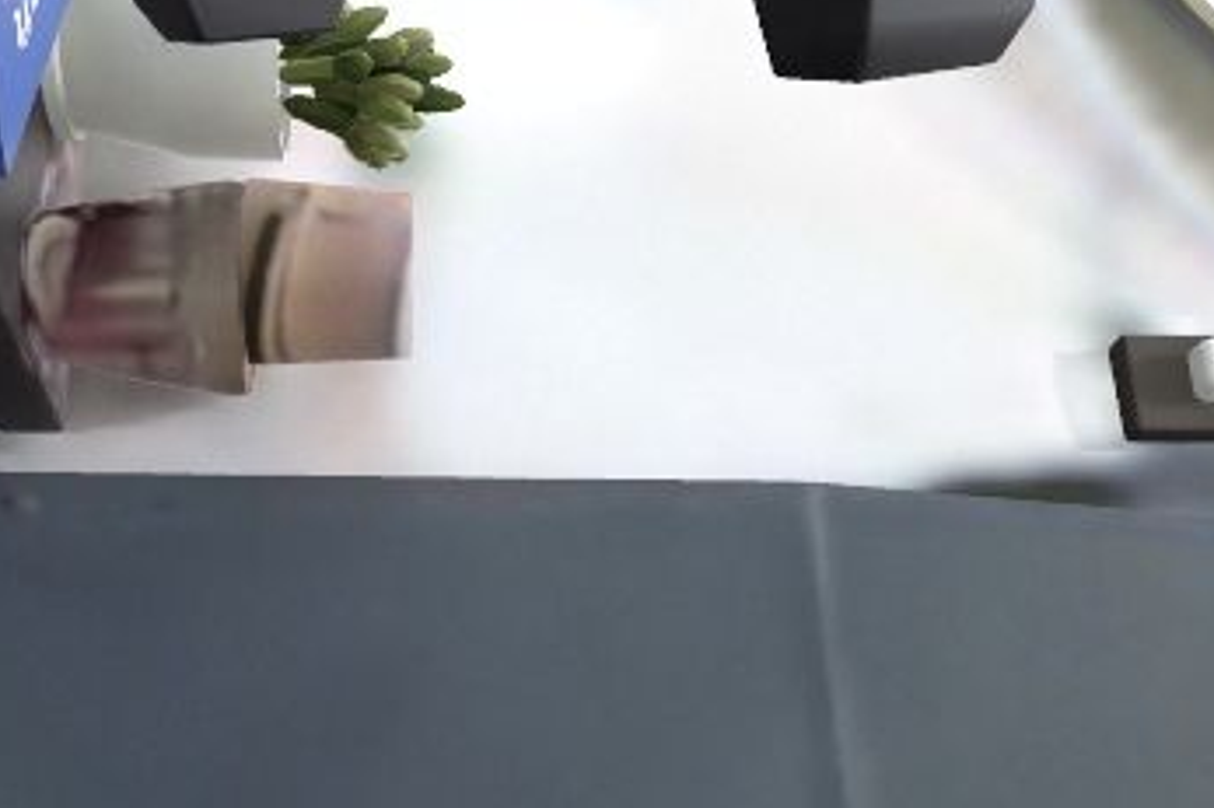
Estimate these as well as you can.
the pinkish cup at pixel x=299, y=253 width - 5.0 centimetres
the brownish-pink cup at pixel x=138, y=316 camera distance - 45.2 centimetres
